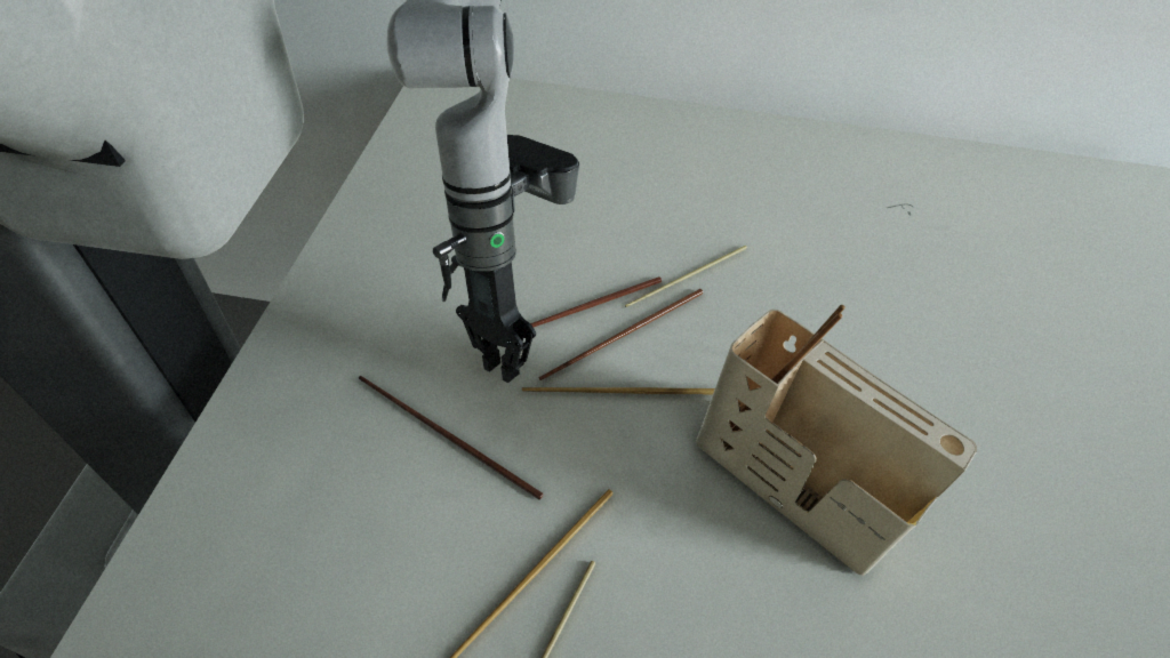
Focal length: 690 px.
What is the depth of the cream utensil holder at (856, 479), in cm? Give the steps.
Physical span ~ 22.2 cm
Edges: (726, 356), (924, 514)
Apparent span = sqrt((924 - 726)**2 + (514 - 356)**2) = 253 px
Distance from the camera = focal length * physical span / apparent span = 690 * 22.2 / 253 = 60.5 cm
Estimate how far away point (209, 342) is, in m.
0.828
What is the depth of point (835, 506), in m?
0.619
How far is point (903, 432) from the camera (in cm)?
57.0
